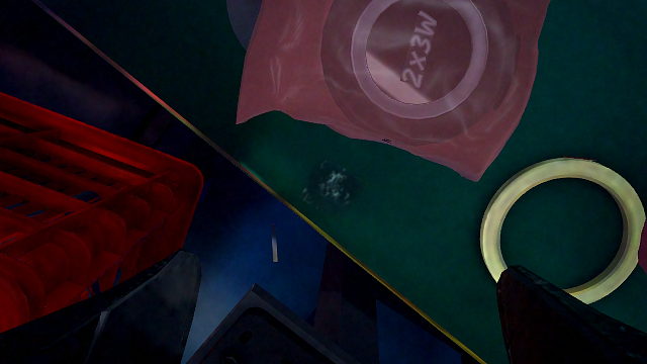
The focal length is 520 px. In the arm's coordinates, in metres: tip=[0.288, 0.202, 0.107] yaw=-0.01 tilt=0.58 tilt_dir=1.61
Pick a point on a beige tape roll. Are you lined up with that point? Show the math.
Beige tape roll: at (631, 210)
Spot straight below the gripper: (353, 142)
Error right in the image ≈ 0.168 m
Error up in the image ≈ -0.033 m
Image right, in the arm's axes = (cos(yaw), sin(yaw)) = (cos(-0.01), sin(-0.01)) = (1.000, -0.010)
Image up, in the arm's axes = (-sin(yaw), cos(yaw)) = (0.010, 1.000)
Move = error right × image right + error up × image up = 0.168 × (1.000, -0.010) + (-0.033) × (0.010, 1.000) = (0.168, -0.035) m
Goal = tip + move = (0.288, 0.202) + (0.168, -0.035) = (0.456, 0.167) m
Distance to move = √(0.168² + (-0.035)²) = 0.172 m
Lined up (within 0.02 m)? 0.172 ≥ 0.02, so no
